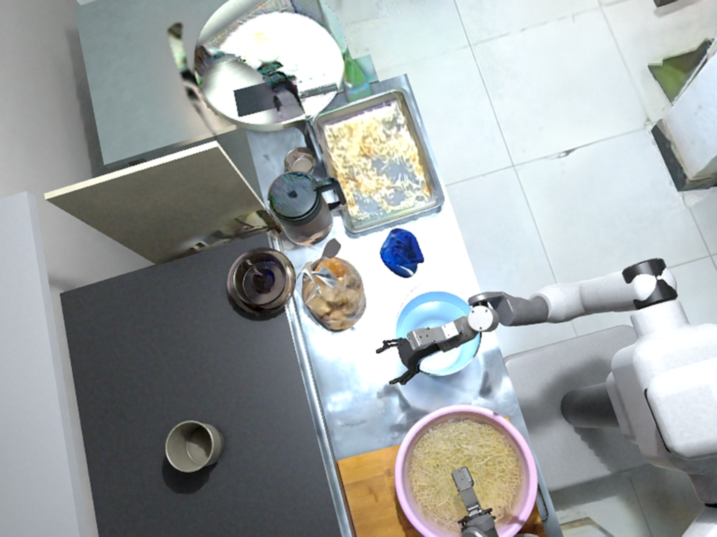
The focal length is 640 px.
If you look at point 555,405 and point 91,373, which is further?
point 555,405

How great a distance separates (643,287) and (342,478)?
0.92 meters

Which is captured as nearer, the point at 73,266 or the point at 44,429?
the point at 44,429

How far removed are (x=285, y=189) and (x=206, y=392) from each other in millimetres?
607

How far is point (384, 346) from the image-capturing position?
1.52 meters

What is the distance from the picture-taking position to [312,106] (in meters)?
1.95

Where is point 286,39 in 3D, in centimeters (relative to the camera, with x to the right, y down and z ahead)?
(-22.7, -71.9, 201.7)

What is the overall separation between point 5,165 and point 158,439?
0.89m

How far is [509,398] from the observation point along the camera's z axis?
5.722 feet

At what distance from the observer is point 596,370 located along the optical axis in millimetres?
2249

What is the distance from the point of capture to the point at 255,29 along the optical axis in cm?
203.8

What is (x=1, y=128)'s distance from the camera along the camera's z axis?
186.6 centimetres

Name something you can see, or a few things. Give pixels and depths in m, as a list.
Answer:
- jug (290, 189): 1.691 m
- large round white disc (222, 43): 2.038 m
- metal tray (371, 143): 1.952 m
- grey cylindrical container (198, 442): 1.753 m

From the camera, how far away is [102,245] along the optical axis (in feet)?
7.60

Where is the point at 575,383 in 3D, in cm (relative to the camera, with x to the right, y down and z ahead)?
(75.8, 40.3, 224.6)

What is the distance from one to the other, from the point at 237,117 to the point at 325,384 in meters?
0.85

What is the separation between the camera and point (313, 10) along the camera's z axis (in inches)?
79.98

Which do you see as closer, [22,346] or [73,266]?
[22,346]
